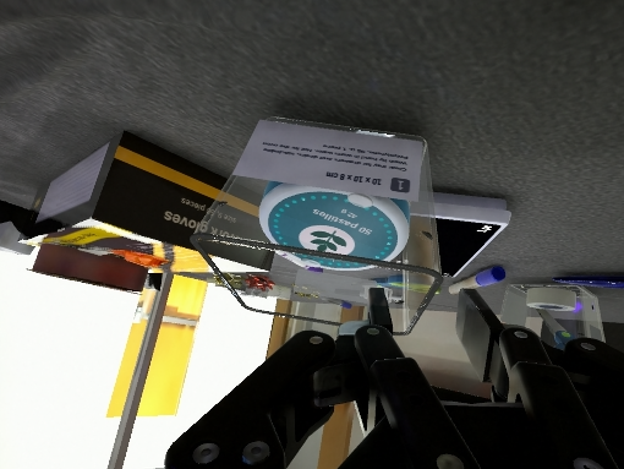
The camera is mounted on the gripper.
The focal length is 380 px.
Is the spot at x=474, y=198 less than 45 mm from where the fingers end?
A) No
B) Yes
A)
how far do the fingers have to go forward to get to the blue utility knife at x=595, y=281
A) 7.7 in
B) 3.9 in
A)
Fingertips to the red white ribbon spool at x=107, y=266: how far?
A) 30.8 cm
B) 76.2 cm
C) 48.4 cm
A)
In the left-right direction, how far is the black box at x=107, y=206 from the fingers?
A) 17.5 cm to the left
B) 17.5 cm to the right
A)
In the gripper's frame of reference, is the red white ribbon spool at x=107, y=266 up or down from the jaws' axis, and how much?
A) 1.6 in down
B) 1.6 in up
A)
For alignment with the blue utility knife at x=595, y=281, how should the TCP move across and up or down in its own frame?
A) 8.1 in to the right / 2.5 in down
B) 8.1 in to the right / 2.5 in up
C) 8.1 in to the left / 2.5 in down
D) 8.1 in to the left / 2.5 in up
A)
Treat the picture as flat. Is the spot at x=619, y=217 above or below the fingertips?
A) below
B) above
B)
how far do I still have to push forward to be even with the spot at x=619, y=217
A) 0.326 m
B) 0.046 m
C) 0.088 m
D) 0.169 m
C)
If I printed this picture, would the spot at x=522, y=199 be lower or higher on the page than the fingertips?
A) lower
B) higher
B)
